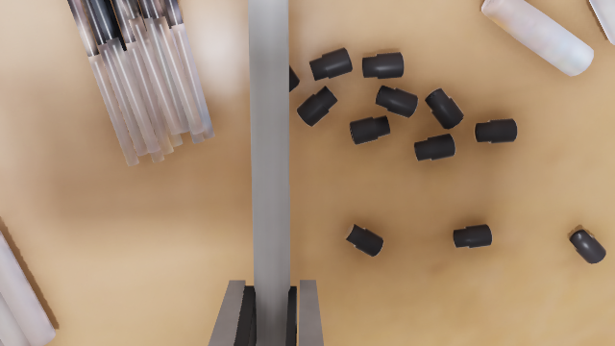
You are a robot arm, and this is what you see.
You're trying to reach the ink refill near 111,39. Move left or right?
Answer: left
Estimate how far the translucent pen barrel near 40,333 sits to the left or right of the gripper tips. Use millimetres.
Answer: left: 88
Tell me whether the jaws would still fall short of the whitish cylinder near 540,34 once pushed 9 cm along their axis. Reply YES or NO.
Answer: NO
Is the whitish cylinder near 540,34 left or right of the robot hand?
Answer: right
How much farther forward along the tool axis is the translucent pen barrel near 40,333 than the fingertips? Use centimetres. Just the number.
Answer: 4.1
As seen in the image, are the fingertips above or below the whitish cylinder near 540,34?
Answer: below
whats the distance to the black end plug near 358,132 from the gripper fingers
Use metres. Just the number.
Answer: 0.064
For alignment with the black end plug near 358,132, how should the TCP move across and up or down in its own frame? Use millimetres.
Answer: right: 26 and up: 28
